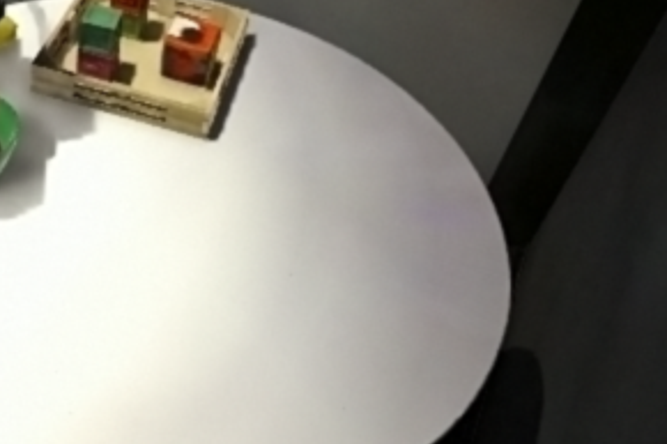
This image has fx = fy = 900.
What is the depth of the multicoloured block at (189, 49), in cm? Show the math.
True size: about 10.5 cm
Endpoints: (181, 82), (197, 18)
Apparent size = sqrt((197 - 181)^2 + (82 - 18)^2) = 66 px
Distance = focal length * true size / apparent size = 900 * 10.5 / 66 = 143.2 cm
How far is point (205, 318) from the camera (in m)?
1.142
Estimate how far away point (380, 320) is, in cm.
119.0
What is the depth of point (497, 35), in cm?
204.2
